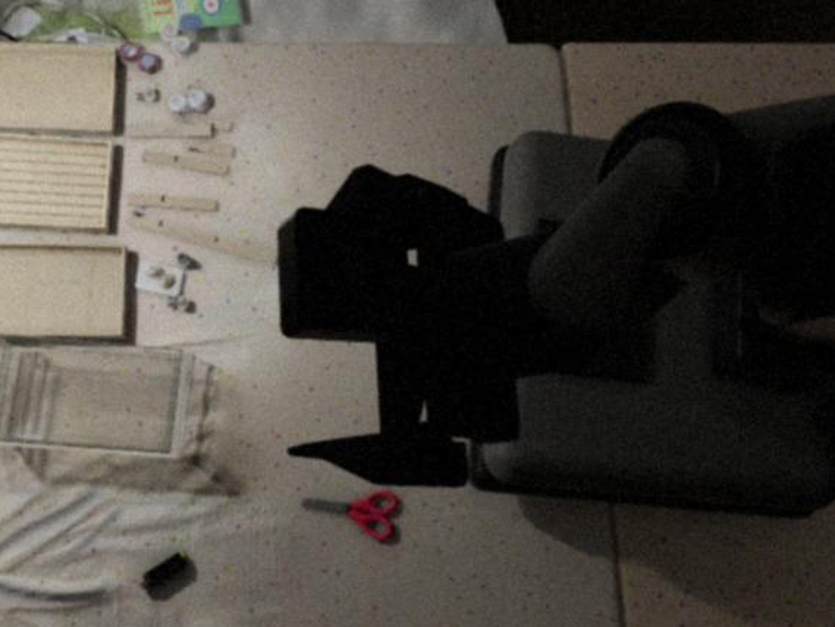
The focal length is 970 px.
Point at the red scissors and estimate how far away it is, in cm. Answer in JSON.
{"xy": [360, 516], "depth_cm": 133.3}
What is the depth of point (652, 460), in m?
1.216
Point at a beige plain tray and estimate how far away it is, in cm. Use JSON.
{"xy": [8, 294], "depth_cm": 132.7}
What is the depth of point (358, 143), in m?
1.449
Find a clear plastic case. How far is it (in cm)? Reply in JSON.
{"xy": [18, 413], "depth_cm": 122.9}
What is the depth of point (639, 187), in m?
0.332
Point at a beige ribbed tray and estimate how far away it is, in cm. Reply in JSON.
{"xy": [13, 197], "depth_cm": 134.4}
